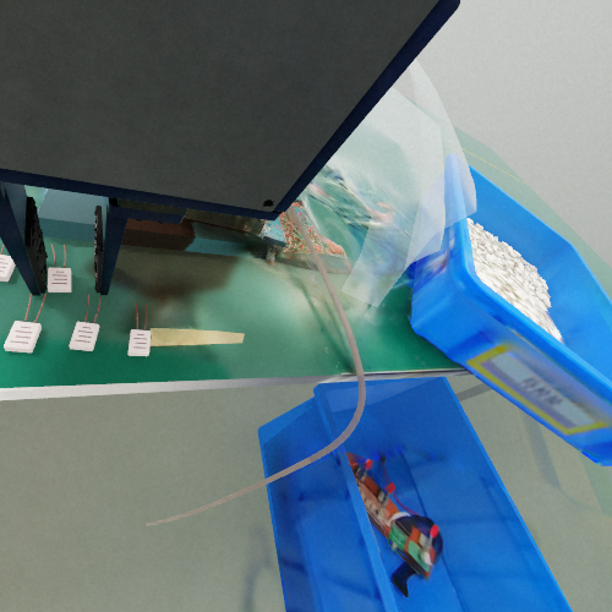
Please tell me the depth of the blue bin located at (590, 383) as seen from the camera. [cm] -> around 27.3 cm
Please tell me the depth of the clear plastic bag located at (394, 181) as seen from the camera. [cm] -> around 32.3 cm
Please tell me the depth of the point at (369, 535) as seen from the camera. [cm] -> around 47.6 cm
